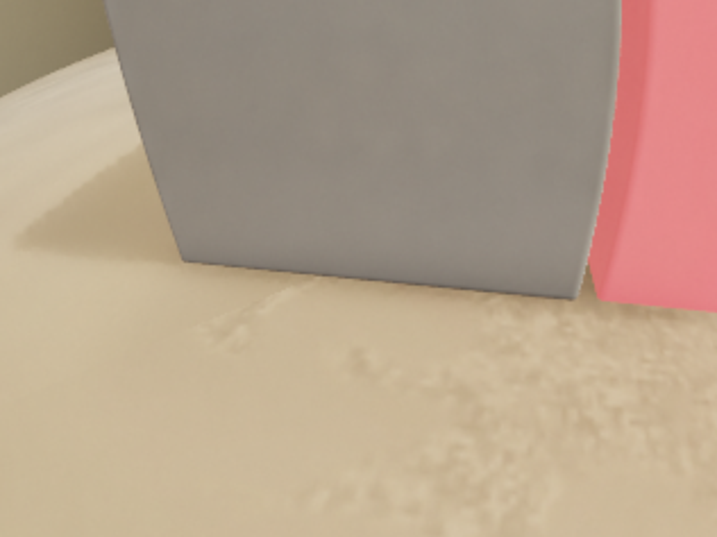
[request] Is the camera closer to point (373, 205) than to point (450, 32)?
[A] Yes
[B] No
[reply] B
[request] Work out how far the grey box near (386, 123) is from the camera's viewpoint.
[A] 15.1 centimeters
[B] 6.2 centimeters
[C] 9.7 centimeters
[D] 23.6 centimeters
[reply] A
[request] Please report the distance between the lens and point (280, 128).
[A] 16.2 centimeters
[B] 7.4 centimeters
[C] 10.9 centimeters
[reply] A
[request] what depth is point (427, 200) at
[A] 16.6 centimeters
[B] 24.6 centimeters
[C] 36.5 centimeters
[reply] A
